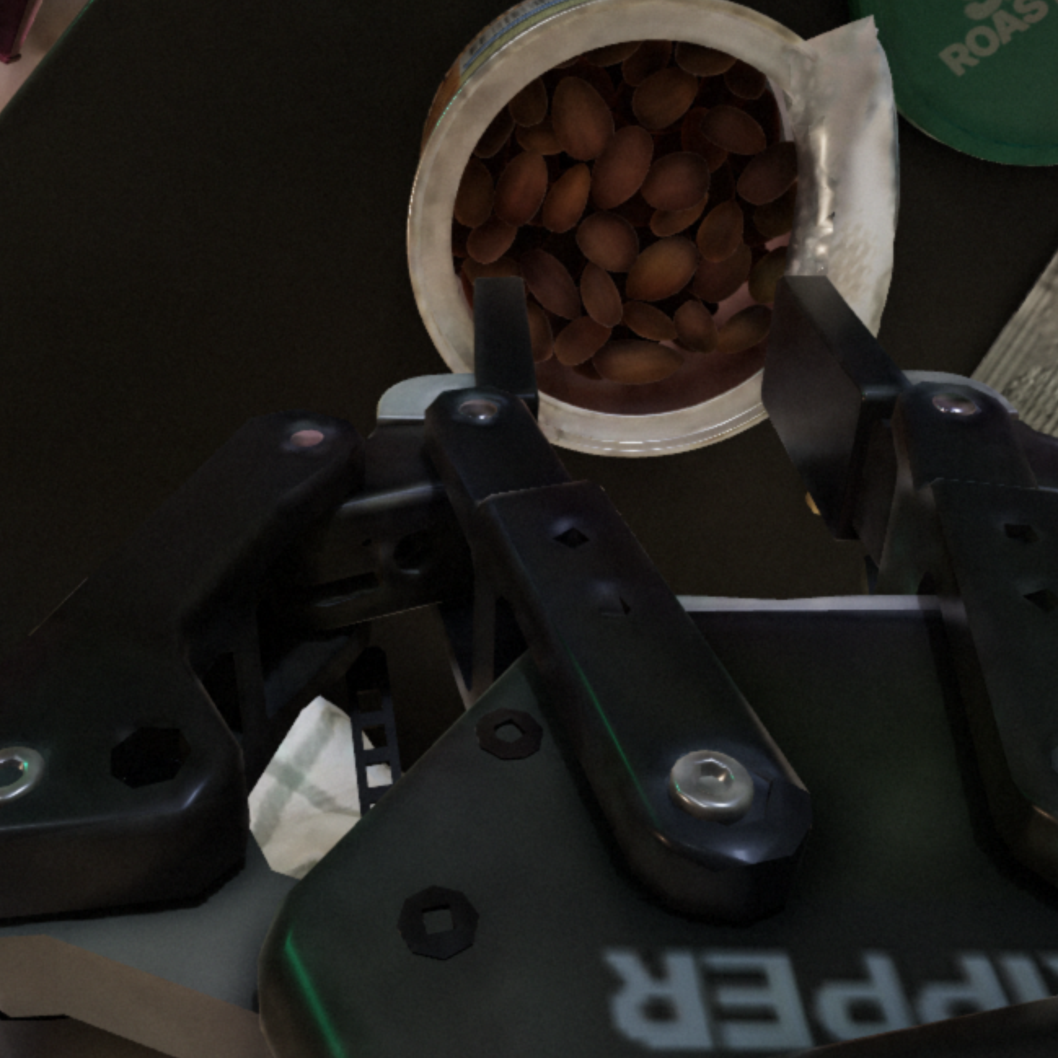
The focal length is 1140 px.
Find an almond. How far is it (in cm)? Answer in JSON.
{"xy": [630, 142], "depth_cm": 21.8}
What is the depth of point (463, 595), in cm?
12.9
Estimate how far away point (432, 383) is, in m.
0.140
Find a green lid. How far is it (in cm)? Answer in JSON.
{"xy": [1055, 28], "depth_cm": 24.2}
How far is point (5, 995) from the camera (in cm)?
8.0
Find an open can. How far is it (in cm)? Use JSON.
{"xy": [843, 201], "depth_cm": 19.8}
